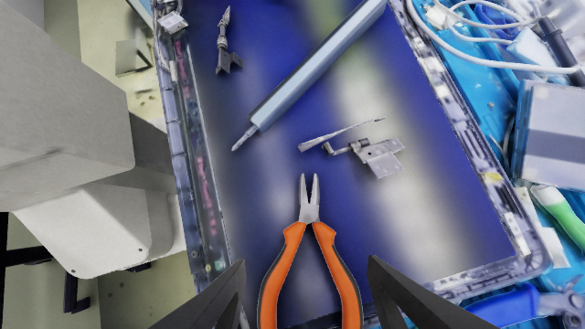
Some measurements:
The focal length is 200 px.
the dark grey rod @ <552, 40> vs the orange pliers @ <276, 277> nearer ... orange pliers
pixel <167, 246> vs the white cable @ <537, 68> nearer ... white cable @ <537, 68>
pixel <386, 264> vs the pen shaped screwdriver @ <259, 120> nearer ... pixel <386, 264>
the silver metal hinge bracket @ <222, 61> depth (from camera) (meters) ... 0.18
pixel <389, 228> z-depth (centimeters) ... 16
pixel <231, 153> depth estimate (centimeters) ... 17
